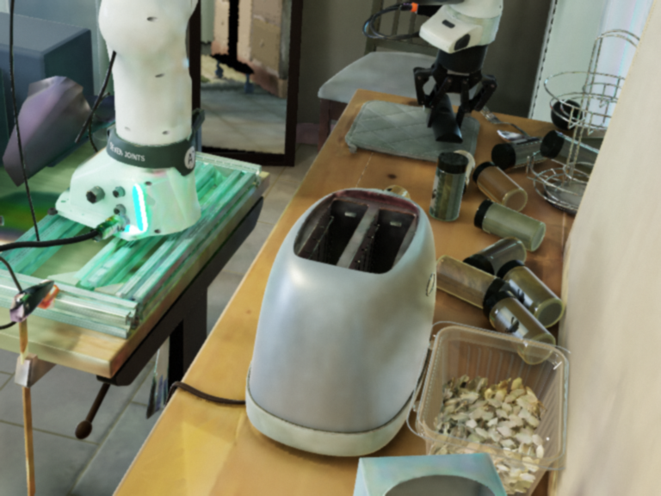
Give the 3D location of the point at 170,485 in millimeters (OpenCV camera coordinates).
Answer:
(-147, 218, 858)

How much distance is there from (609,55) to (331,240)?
1.76 metres

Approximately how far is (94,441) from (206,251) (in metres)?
0.88

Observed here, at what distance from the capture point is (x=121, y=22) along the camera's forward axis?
117.6cm

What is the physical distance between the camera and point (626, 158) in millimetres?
971

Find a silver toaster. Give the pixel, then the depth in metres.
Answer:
(360,296), 0.838 metres

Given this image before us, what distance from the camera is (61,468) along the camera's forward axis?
2.07m

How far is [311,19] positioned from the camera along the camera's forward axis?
11.058 ft

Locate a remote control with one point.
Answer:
(448, 134)

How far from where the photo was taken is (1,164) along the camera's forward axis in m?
1.63

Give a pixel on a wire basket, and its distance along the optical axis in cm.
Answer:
[559,195], 142.9 cm

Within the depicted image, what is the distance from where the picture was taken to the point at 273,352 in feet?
2.86

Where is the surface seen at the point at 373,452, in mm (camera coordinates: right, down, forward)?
(43, 202, 921)

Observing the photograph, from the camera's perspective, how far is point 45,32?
1628 mm

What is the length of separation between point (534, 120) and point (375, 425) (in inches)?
38.17

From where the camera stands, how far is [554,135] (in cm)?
143.6

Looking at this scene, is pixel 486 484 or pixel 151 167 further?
pixel 151 167

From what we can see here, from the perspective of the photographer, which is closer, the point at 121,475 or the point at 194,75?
the point at 121,475

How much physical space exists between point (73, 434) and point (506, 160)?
1.25 m

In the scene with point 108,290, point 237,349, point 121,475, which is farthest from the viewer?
point 121,475
